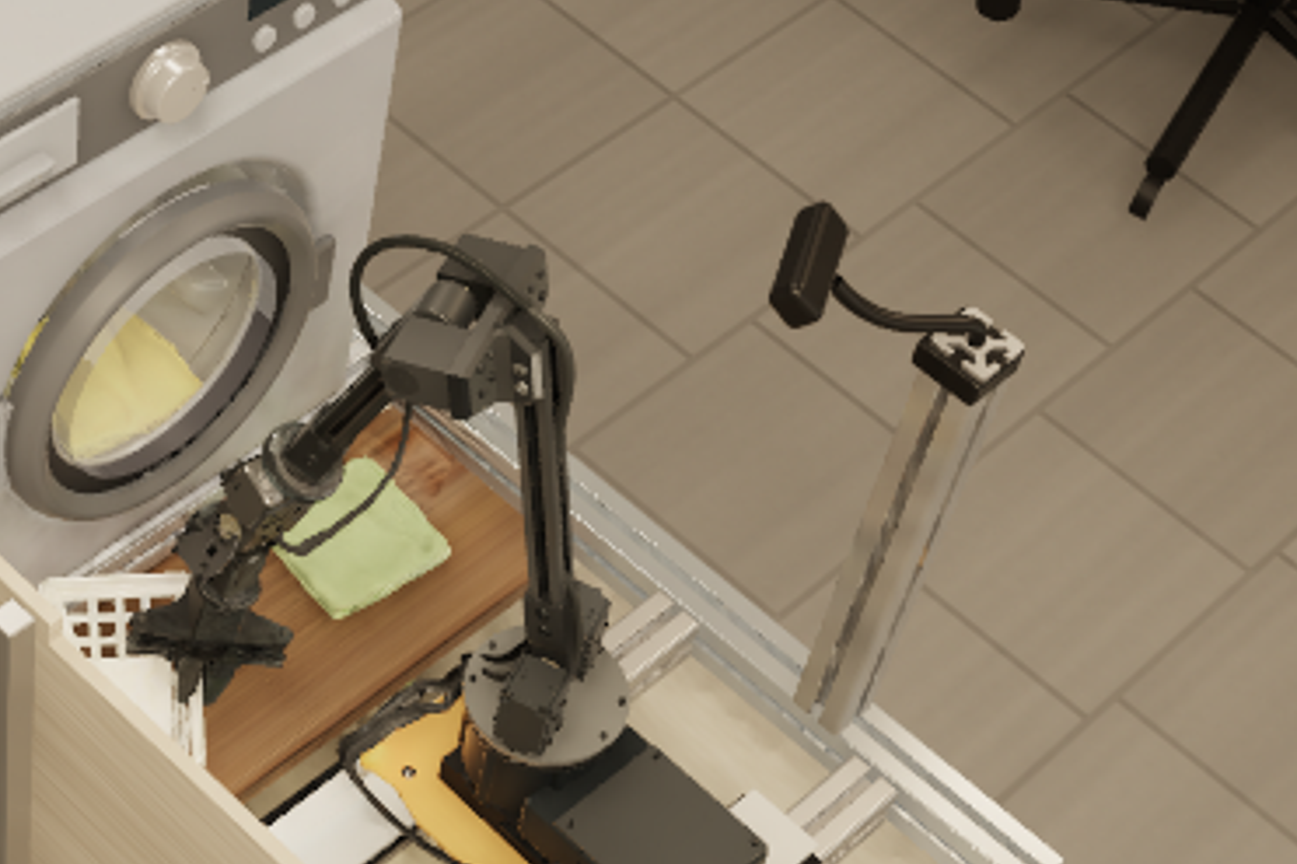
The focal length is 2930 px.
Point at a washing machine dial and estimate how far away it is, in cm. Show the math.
Position in the image: (166, 85)
Edge pixels: (138, 115), (198, 54)
Apparent size = sqrt((198 - 138)^2 + (115 - 54)^2) = 86 px
Real size: about 4.8 cm
Distance from the camera = focal length * real size / apparent size = 2930 * 4.8 / 86 = 163.5 cm
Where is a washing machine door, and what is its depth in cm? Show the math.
Position in the image: (82, 407)
Edge pixels: (24, 500), (296, 203)
Apparent size = sqrt((296 - 24)^2 + (500 - 203)^2) = 403 px
Real size: about 24.5 cm
Distance from the camera = focal length * real size / apparent size = 2930 * 24.5 / 403 = 178.1 cm
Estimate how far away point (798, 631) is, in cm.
312.5
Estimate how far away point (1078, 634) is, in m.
3.166
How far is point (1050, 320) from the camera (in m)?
3.447
